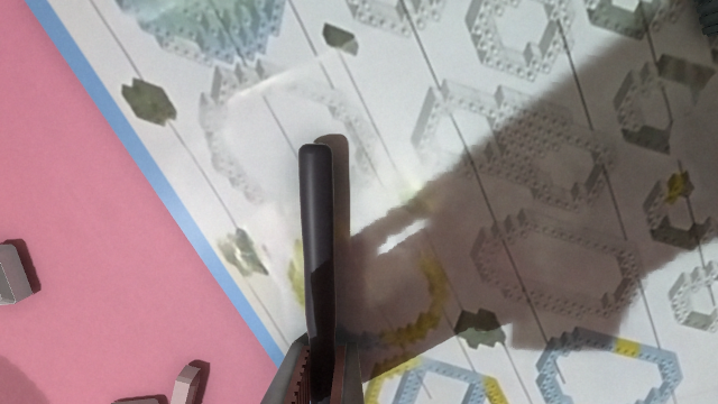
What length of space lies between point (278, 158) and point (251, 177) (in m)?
0.011

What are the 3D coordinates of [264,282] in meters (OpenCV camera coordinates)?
(-0.033, 0.028, 0.103)

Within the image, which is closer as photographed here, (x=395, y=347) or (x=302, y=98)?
(x=302, y=98)

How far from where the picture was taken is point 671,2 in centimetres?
8.2

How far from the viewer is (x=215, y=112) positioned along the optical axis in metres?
0.089

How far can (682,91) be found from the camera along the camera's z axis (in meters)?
0.088

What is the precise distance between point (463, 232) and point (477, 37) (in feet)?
0.195

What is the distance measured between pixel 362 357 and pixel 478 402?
4.9cm

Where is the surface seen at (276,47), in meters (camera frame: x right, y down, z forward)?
(-0.024, -0.045, 0.084)

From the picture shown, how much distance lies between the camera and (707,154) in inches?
3.63

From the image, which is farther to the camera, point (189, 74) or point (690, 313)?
point (690, 313)

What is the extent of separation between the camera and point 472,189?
0.309ft

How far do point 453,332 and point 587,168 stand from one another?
0.071 meters

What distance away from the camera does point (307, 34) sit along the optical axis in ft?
0.274

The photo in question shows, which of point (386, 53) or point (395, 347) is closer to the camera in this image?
point (386, 53)

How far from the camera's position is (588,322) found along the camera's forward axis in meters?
0.106

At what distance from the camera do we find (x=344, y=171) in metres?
0.093

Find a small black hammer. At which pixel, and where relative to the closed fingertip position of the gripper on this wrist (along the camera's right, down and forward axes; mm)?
(313, 214), offset (0, -59, -21)
